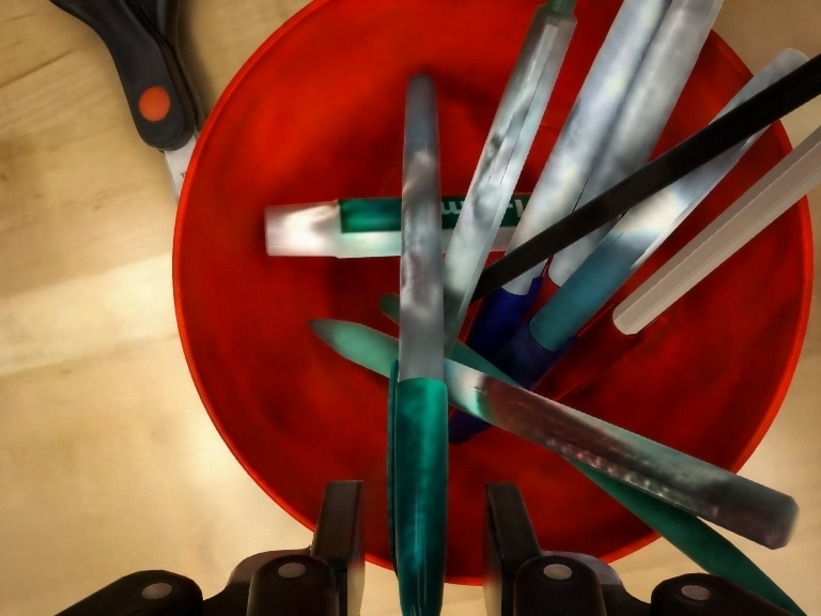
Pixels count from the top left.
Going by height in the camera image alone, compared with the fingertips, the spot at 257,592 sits lower.
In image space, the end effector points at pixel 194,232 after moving up.
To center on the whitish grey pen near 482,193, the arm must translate right.
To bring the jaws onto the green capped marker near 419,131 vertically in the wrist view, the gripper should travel 7.9 cm up.
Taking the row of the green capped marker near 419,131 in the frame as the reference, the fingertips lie below it.
